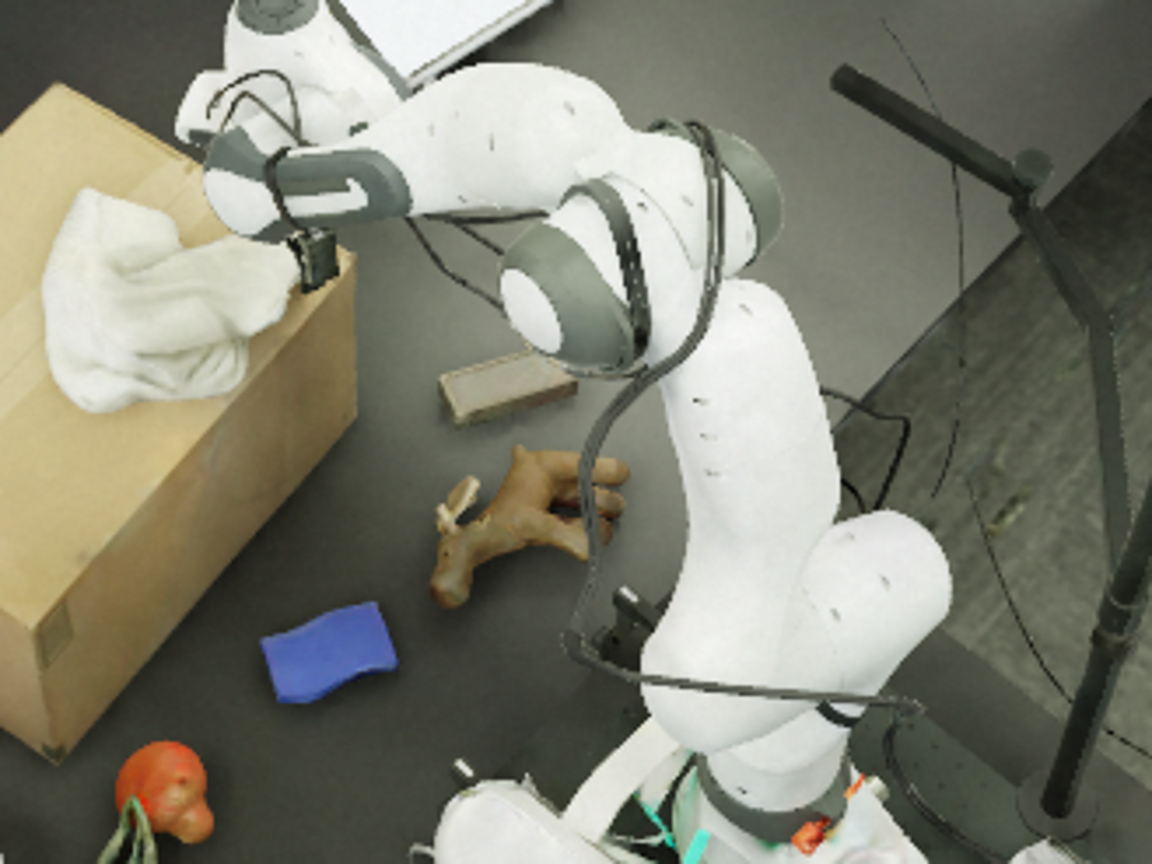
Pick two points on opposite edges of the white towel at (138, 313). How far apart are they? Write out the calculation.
Real size: about 19.5 cm
Edge pixels: (42, 287), (247, 344)
Size in the image = sqrt((247 - 42)^2 + (344 - 287)^2) = 213 px
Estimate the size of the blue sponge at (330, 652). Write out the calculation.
Real size: about 11.7 cm
Edge pixels: (270, 676), (387, 631)
Size in the image = sqrt((387 - 270)^2 + (676 - 631)^2) = 125 px
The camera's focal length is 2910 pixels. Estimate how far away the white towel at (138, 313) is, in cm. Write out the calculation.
Distance from the camera = focal length * real size / size in the image = 2910 * 19.5 / 213 = 266.4 cm
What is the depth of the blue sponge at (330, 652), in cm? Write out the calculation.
Distance from the camera = focal length * real size / size in the image = 2910 * 11.7 / 125 = 272.4 cm
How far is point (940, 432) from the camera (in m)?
3.78
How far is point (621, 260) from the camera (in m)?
2.01
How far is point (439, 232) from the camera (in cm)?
301.5
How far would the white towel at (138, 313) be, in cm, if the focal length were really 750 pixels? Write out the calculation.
Distance from the camera = focal length * real size / size in the image = 750 * 19.5 / 213 = 68.7 cm
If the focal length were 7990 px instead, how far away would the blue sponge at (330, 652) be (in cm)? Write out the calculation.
Distance from the camera = focal length * real size / size in the image = 7990 * 11.7 / 125 = 747.9 cm
